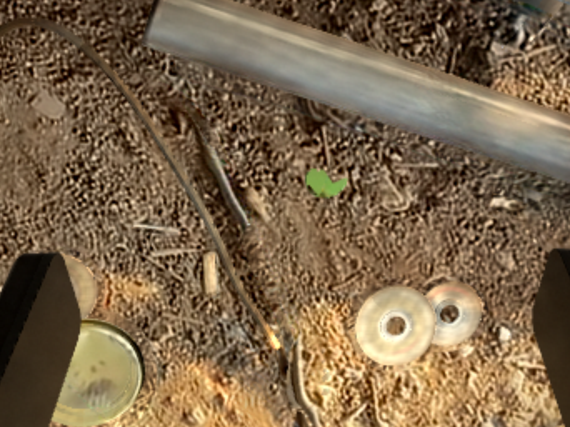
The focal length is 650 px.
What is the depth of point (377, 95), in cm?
41.9
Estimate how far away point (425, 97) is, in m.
0.423
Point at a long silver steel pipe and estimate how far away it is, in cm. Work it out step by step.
Position in the image: (429, 102)
Edges: (543, 174), (563, 113)
Apparent size = √((563 - 543)² + (174 - 113)²) = 64 px
Actual size ≈ 4.4 cm
Depth = focal length · actual size / apparent size = 650 · 4.4 / 64 = 44.7 cm
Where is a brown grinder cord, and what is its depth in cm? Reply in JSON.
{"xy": [217, 241], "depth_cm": 45.5}
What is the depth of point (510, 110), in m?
0.434
